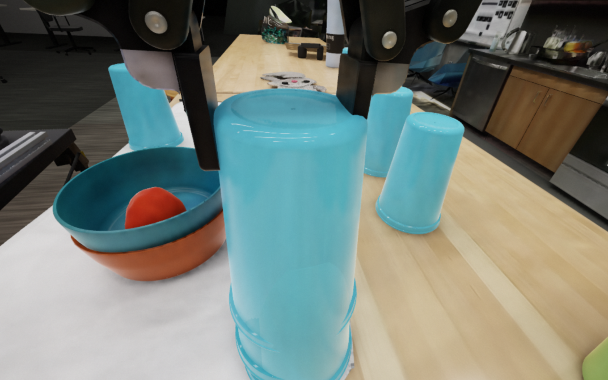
<question>Depth to the orange bowl @ column 152, row 266, please. In cm, please. Return JSON.</question>
<answer>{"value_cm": 20.5}</answer>
<question>What's the distance from my viewpoint to the spot at column 47, row 212? In cm, please. Return JSON.</question>
<answer>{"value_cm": 29.5}</answer>
<question>I want the one farther from the camera, the spot at column 389, row 156 or the gray crocheted animal @ column 303, row 81. Return JSON.</question>
<answer>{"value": "gray crocheted animal @ column 303, row 81"}</answer>
<question>What's the distance between the blue cup @ column 413, row 155 and the orange bowl @ column 152, row 266? In cm, please. Return JSON.</question>
<answer>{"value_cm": 23.6}</answer>
<question>In this picture, how far from the camera is the blue cup @ column 413, row 155? In cm, please. Return JSON.</question>
<answer>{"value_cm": 23.2}</answer>
<question>Is the spot at column 408, row 342 nearer the camera than the spot at column 43, row 215, or is it the reverse? Return JSON.</question>
<answer>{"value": "spot at column 408, row 342"}</answer>
<question>i need the depth for the spot at column 253, row 313
In cm, please. Return JSON.</question>
<answer>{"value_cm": 12.6}</answer>
